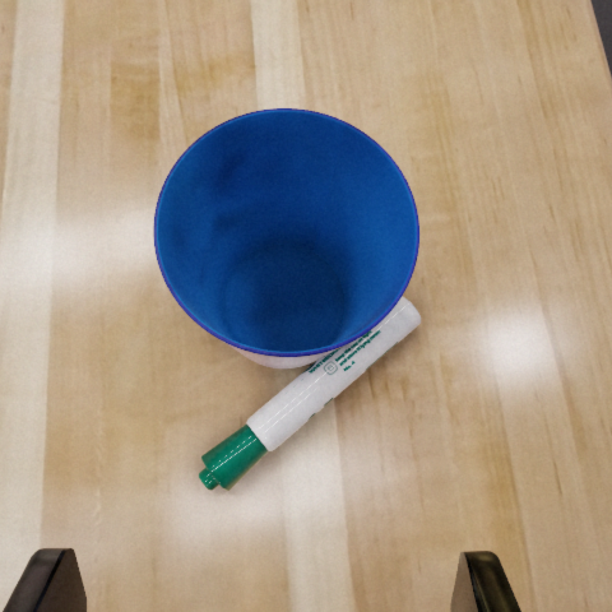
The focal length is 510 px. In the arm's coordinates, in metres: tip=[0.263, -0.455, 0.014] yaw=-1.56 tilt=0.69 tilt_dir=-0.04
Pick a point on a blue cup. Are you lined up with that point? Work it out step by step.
Blue cup: pixel (324, 233)
Spot straight below the gripper: (269, 492)
Offset right in the picture ≈ 0.023 m
Offset up in the picture ≈ 0.112 m
Picture right, in the arm's axes = (cos(yaw), sin(yaw)) = (cos(-1.56), sin(-1.56)) = (0.011, -1.000)
Picture up, in the arm's axes = (-sin(yaw), cos(yaw)) = (1.000, 0.011)
Move = offset right * picture right + offset up * picture up = 0.023 * (0.011, -1.000) + 0.112 * (1.000, 0.011) = (0.112, -0.022) m
New position = tip + move = (0.263, -0.455) + (0.112, -0.022) = (0.375, -0.477) m
Length of the move = sqrt(0.112^2 + (-0.022)^2) = 0.114 m
Lined up (within 0.02 m)? 0.114 >= 0.02, so no
